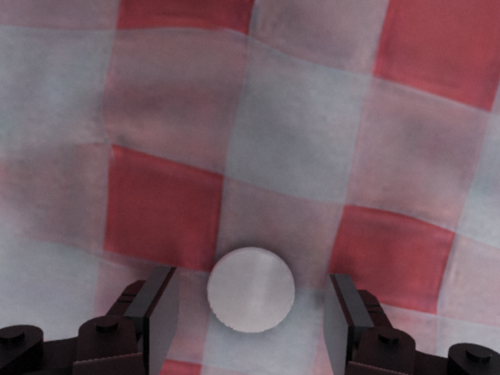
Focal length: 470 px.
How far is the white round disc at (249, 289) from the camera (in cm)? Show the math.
Real size ≈ 2.9 cm
Edges: (207, 289), (294, 289)
Apparent size = 294 - 207 = 87 px
Depth = focal length * real size / apparent size = 470 * 2.9 / 87 = 15.7 cm
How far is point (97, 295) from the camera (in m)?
0.164
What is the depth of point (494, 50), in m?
0.153
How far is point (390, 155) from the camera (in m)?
0.158
